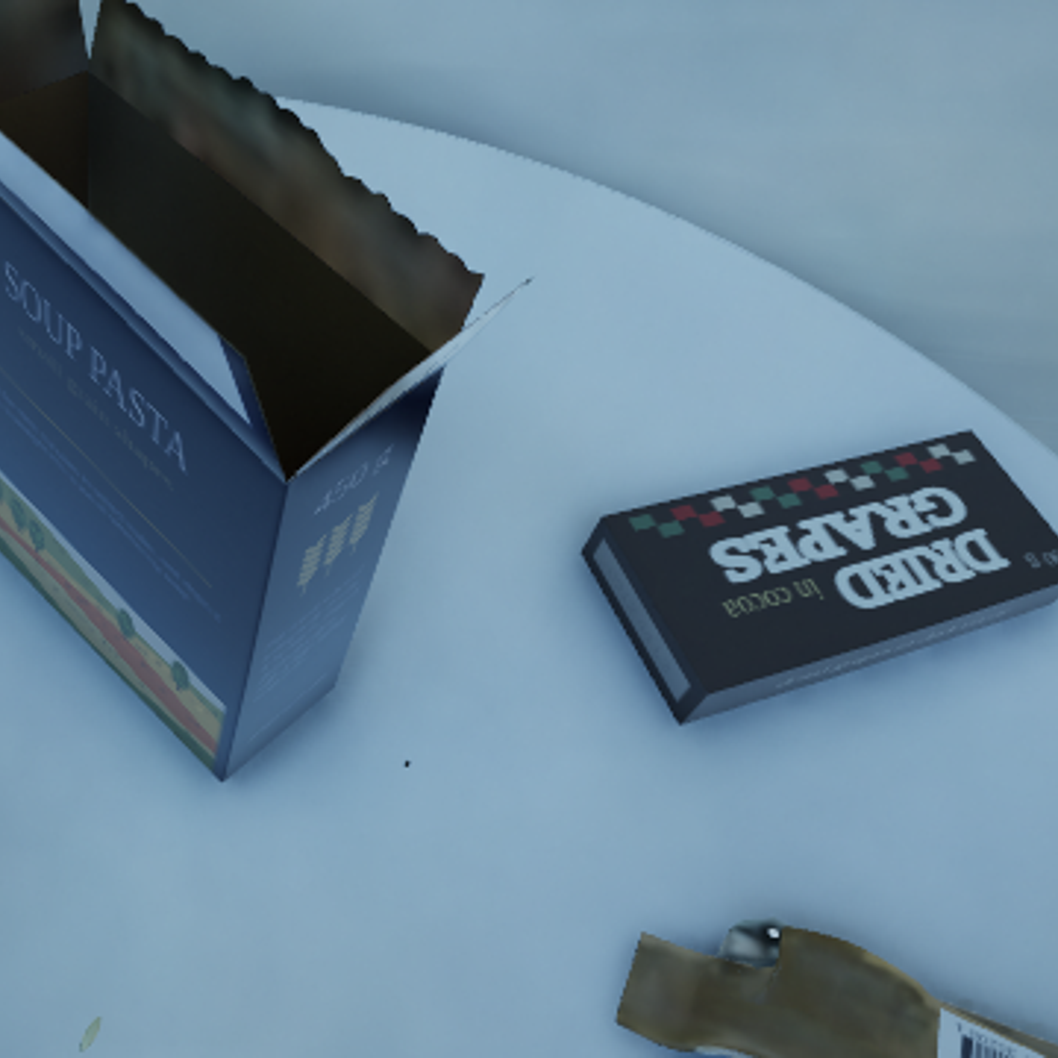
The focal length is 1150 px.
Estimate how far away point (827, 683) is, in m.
0.351
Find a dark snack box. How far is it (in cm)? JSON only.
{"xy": [724, 618], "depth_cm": 33.2}
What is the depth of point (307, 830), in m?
0.292
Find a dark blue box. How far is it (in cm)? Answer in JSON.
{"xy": [95, 286], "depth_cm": 20.7}
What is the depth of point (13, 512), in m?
0.299
